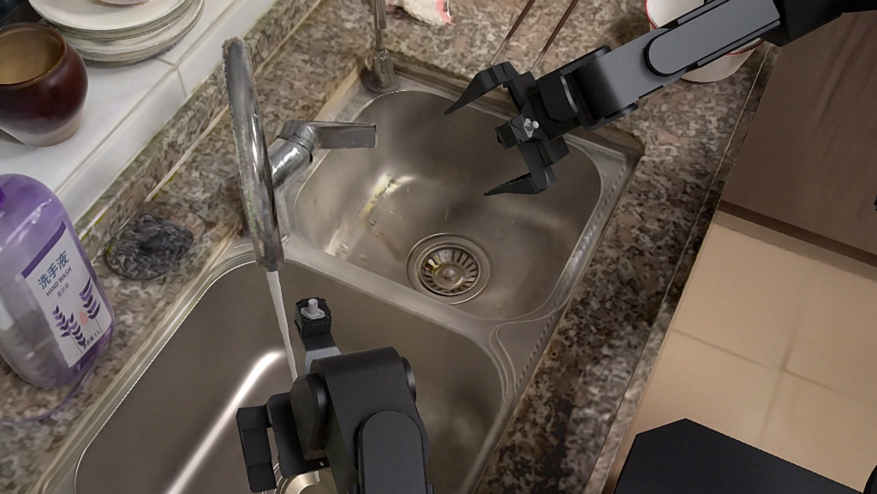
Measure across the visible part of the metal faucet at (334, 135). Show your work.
True span ≈ 11.3 cm
Opposite edges: (275, 133), (376, 138)
Apparent span = √((376 - 275)² + (138 - 133)²) = 101 px
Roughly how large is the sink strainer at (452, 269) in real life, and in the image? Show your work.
True span ≈ 8.2 cm
Opposite edges: (419, 269), (480, 269)
Apparent span = 480 - 419 = 61 px
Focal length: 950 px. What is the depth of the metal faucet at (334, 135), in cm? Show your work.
Distance from the camera = focal length · true span / apparent span = 950 · 11.3 / 101 = 106.3 cm
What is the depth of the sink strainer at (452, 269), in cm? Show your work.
Distance from the camera = focal length · true span / apparent span = 950 · 8.2 / 61 = 127.7 cm
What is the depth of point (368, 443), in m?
0.620
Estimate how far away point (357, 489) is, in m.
0.610
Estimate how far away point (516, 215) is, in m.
1.291
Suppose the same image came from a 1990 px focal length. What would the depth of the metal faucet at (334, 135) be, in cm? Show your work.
Distance from the camera = focal length · true span / apparent span = 1990 · 11.3 / 101 = 222.6 cm
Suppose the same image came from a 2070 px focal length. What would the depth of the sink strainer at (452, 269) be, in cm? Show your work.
Distance from the camera = focal length · true span / apparent span = 2070 · 8.2 / 61 = 278.3 cm
